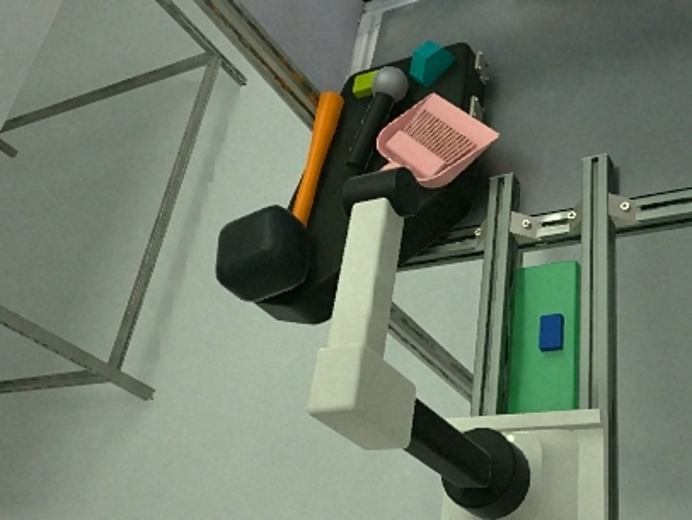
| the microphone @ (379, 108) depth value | 107.8cm |
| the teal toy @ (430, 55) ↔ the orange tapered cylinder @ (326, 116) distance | 16.3cm |
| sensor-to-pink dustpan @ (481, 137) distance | 99.6cm |
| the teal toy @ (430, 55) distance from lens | 107.1cm |
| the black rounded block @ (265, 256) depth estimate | 98.6cm |
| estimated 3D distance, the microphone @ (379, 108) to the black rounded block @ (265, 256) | 25.0cm |
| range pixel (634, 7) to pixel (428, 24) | 32.5cm |
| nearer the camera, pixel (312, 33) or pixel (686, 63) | Pixel (686, 63) |
